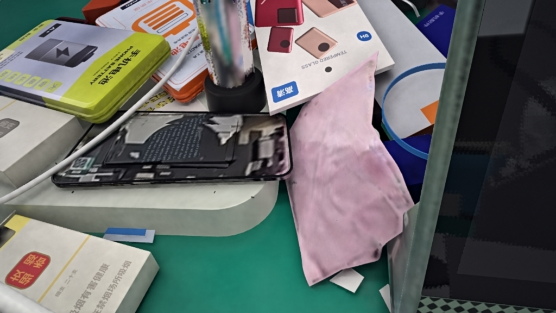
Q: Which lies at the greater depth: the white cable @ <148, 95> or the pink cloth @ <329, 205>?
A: white cable
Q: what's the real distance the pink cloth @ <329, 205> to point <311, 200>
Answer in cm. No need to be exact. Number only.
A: 2
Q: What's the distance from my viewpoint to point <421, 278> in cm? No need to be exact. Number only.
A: 12
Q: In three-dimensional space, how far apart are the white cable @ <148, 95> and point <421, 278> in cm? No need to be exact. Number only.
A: 21
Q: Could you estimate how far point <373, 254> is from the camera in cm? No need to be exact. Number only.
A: 17
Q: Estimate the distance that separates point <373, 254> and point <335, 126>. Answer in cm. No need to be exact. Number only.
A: 7
